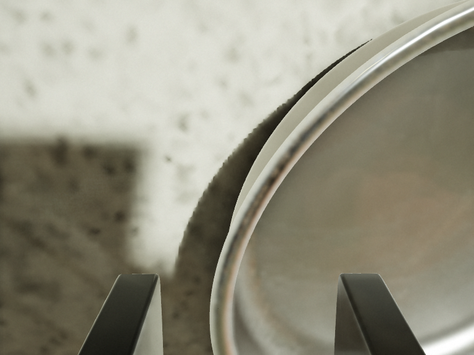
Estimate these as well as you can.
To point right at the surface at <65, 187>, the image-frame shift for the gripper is up.
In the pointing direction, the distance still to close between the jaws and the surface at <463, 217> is 54mm.
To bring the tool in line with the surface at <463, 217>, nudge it right.
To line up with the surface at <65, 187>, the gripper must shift left.
